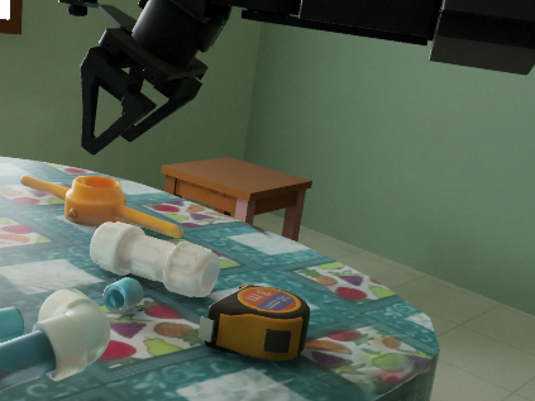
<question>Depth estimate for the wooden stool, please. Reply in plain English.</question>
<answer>Close to 225.6 centimeters.</answer>
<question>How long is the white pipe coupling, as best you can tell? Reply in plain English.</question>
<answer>It's 10.4 centimeters long.</answer>
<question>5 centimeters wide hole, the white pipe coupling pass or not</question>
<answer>yes</answer>
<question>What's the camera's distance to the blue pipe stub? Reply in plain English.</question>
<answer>Its depth is about 51.8 centimeters.</answer>
